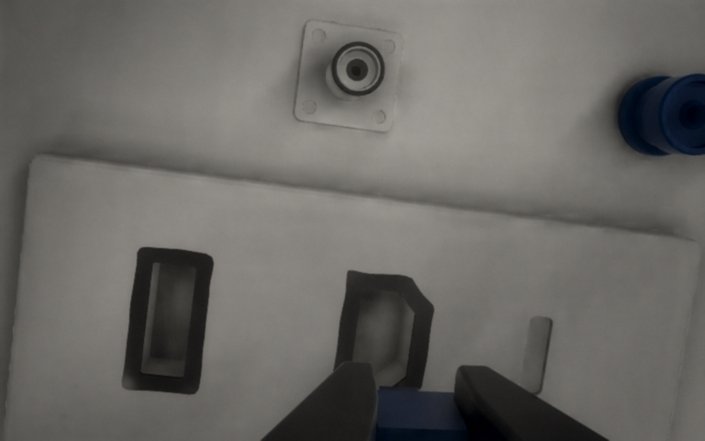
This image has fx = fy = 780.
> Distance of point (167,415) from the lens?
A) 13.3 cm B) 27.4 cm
A
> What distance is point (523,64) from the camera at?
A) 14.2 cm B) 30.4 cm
A
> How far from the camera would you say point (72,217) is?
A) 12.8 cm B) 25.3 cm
A
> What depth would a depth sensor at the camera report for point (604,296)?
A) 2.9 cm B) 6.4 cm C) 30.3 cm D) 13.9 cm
D
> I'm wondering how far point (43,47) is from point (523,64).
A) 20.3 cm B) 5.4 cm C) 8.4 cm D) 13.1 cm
C
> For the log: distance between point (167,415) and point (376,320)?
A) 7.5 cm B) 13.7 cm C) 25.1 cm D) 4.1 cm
D
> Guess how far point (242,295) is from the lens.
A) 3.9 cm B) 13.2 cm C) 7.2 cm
B
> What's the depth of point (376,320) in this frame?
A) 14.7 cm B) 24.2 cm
A
